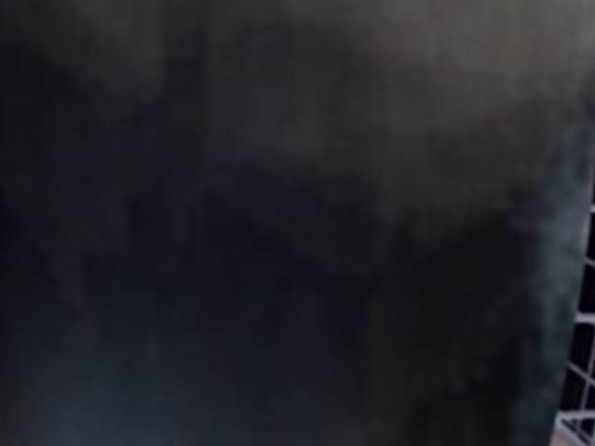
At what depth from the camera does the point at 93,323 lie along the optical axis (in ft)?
0.131

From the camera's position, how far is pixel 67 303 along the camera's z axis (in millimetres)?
40

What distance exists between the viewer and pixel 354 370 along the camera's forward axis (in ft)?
0.143

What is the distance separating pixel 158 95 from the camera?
0.125 feet

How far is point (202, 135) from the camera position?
3.9 cm

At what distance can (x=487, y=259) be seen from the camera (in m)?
0.047

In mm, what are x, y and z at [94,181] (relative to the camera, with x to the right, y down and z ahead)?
(-11, -2, 39)

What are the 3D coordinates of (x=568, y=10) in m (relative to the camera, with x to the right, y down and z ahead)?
(0.020, -0.015, 0.050)

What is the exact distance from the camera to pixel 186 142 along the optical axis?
0.039m

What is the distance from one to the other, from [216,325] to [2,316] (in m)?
0.013

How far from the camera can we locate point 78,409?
0.134 ft

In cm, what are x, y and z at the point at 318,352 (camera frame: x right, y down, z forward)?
(0.1, 0.8, 4.3)

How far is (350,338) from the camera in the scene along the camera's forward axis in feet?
0.141
